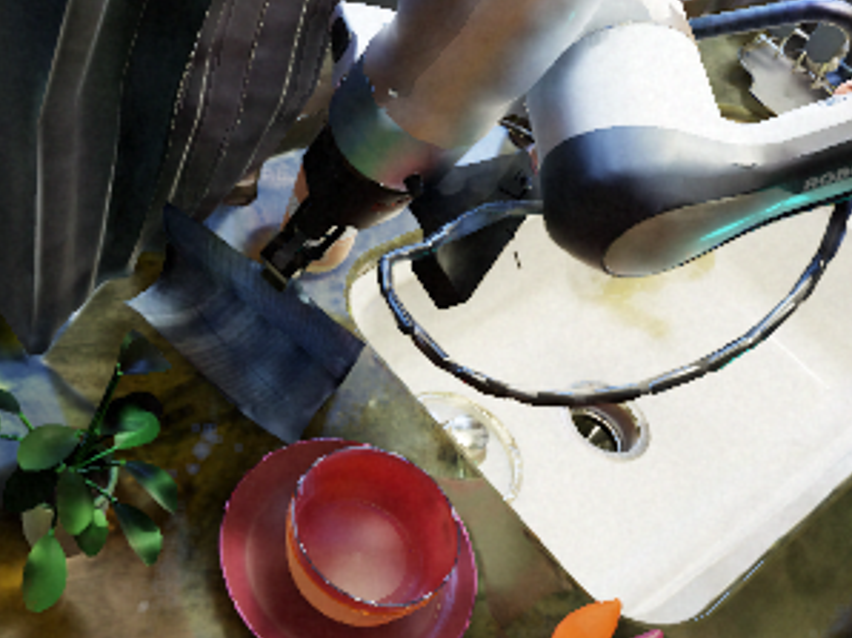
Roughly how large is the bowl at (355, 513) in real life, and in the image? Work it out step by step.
Real span ≈ 11.8 cm
Edge pixels: (292, 529), (459, 529)
Apparent span = 459 − 292 = 167 px
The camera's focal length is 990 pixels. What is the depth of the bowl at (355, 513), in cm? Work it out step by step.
Depth = focal length × real span ÷ apparent span = 990 × 11.8 ÷ 167 = 70.0 cm
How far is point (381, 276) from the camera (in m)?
0.540
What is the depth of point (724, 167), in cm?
48.1
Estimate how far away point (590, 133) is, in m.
0.504
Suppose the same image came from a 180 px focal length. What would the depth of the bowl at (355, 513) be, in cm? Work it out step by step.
Depth = focal length × real span ÷ apparent span = 180 × 11.8 ÷ 167 = 12.7 cm
